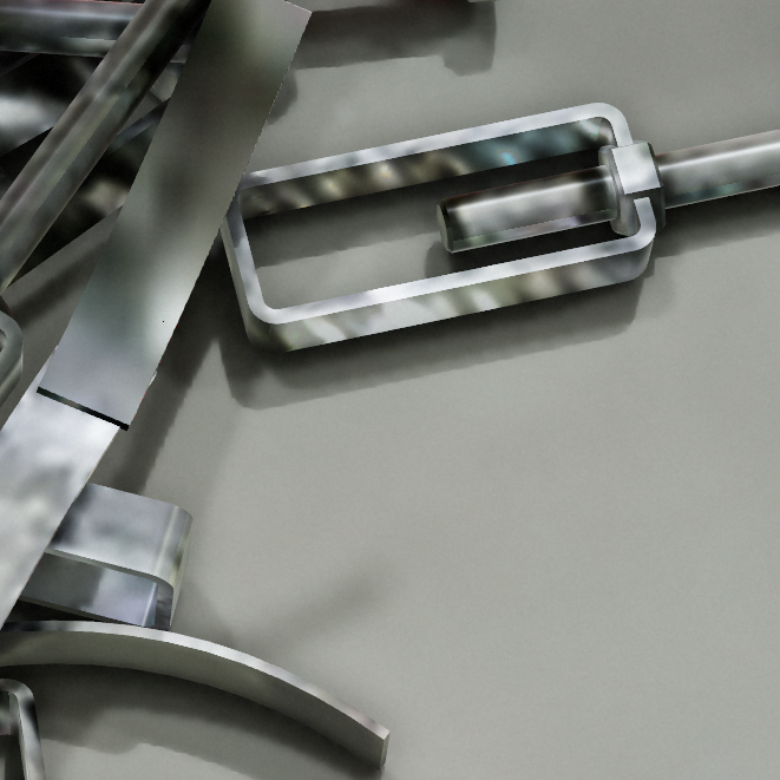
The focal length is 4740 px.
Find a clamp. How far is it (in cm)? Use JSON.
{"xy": [628, 176], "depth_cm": 82.8}
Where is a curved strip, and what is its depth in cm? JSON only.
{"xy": [28, 642], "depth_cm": 79.9}
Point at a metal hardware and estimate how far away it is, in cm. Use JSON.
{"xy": [98, 109], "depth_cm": 80.0}
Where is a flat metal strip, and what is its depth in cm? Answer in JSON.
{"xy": [31, 469], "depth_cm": 78.6}
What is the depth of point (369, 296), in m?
0.820
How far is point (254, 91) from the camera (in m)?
0.810
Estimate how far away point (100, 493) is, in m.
0.789
